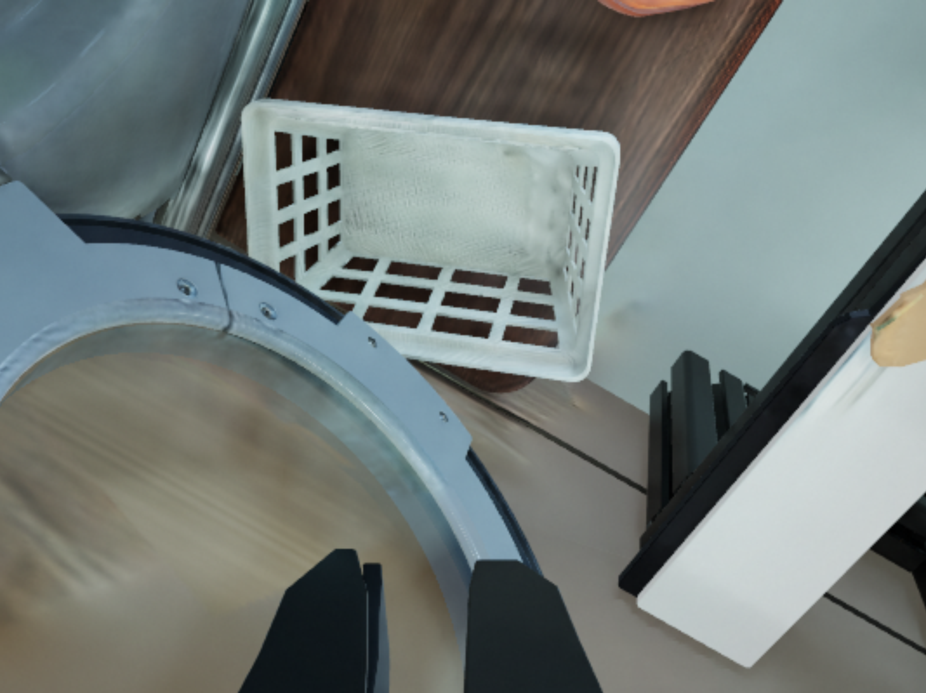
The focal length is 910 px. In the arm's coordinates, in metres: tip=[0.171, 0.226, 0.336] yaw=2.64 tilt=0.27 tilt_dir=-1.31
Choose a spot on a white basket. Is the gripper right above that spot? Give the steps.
White basket: pixel (402, 216)
Spot straight below the gripper: (580, 153)
Error right in the image ≈ -0.083 m
Error up in the image ≈ -0.038 m
Image right, in the arm's axes = (cos(yaw), sin(yaw)) = (cos(2.64), sin(2.64)) = (-0.877, 0.481)
Image up, in the arm's axes = (-sin(yaw), cos(yaw)) = (-0.481, -0.877)
Move = error right × image right + error up × image up = -0.083 × (-0.877, 0.481) + (-0.038) × (-0.481, -0.877) = (0.091, -0.007) m
Target = tip + move = (0.171, 0.226) + (0.091, -0.007) = (0.262, 0.219) m
Distance to move = √(0.091² + (-0.007)²) = 0.091 m
Lined up (within 0.02 m)? 0.091 ≥ 0.02, so no
